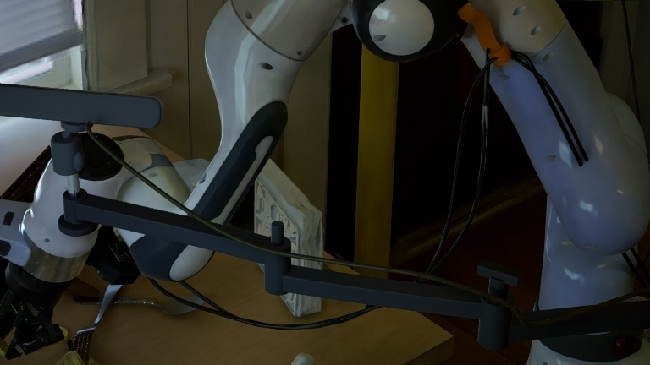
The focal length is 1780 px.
### Find the distance between the spot at x=7, y=125 and the fork at pixel x=112, y=290.
Straight line: 0.52 m.

### How far is the spoon at pixel x=168, y=307 from where the picture was taken?
2.51 m or so.

### How far apart, point to point, are the spoon at pixel x=168, y=307 and the spot at x=618, y=303?
approx 0.98 m

### Given the spot at x=618, y=303 and the spot at x=7, y=125, return the one farther from the camera.
The spot at x=7, y=125 is the more distant one.

### How far is the spot at x=166, y=45 away from the spot at x=84, y=352?
Roughly 0.90 m in a straight line.

